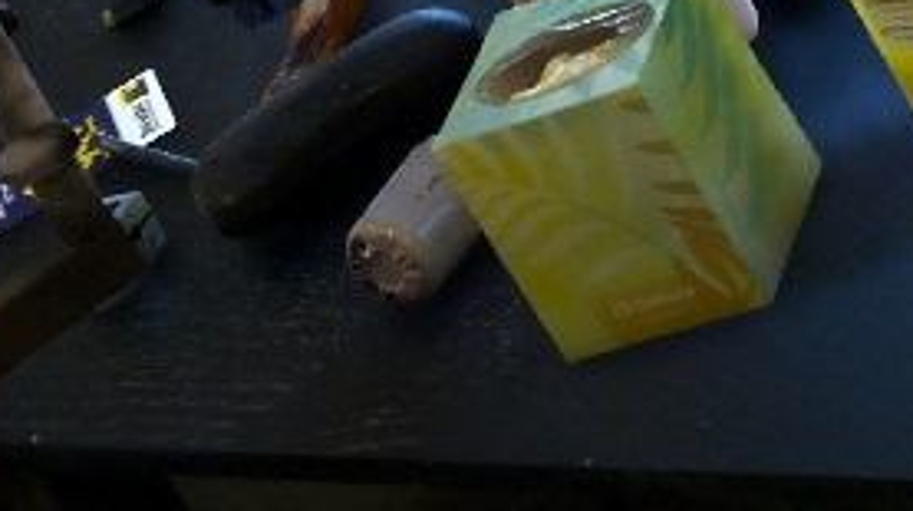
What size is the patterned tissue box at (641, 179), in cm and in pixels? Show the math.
Real size ≈ 18.0 cm
Endpoints: (533, 3), (725, 316)
Size in pixels = √((725 - 533)² + (316 - 3)²) = 367 px
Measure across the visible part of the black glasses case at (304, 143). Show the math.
Real size ≈ 16.9 cm
Endpoints: (204, 210), (477, 28)
Size in pixels = √((477 - 204)² + (210 - 28)²) = 328 px
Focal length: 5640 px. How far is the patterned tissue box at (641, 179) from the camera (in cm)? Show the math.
Depth = focal length × real size / size in pixels = 5640 × 18.0 / 367 = 276.6 cm
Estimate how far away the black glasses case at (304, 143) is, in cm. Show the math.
Depth = focal length × real size / size in pixels = 5640 × 16.9 / 328 = 290.6 cm
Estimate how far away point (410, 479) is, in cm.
264.6
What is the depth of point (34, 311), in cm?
205.9
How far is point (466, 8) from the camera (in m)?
3.038
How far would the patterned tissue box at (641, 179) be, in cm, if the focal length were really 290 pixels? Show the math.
Depth = focal length × real size / size in pixels = 290 × 18.0 / 367 = 14.2 cm
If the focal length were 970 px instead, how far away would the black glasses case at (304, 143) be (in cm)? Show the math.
Depth = focal length × real size / size in pixels = 970 × 16.9 / 328 = 50.0 cm
